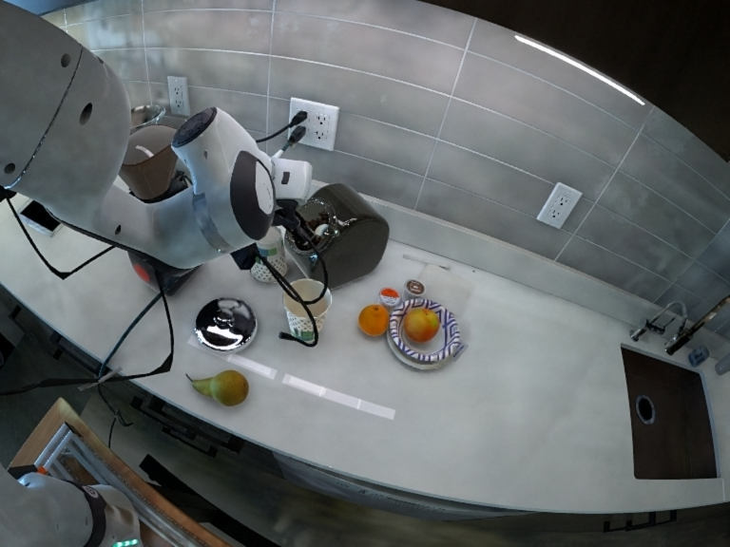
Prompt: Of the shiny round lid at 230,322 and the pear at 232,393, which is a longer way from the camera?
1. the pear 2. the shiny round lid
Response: 2

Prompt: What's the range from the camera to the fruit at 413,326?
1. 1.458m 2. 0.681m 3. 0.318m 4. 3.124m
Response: 2

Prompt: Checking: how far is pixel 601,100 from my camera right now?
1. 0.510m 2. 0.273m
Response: 1

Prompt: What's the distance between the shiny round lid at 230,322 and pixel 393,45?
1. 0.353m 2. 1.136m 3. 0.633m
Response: 3

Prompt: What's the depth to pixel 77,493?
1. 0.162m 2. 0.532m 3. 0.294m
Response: 3

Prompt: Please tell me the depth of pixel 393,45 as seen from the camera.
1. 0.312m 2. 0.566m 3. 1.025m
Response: 2

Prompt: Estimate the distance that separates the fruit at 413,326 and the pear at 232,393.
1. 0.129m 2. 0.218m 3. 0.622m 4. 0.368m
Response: 4

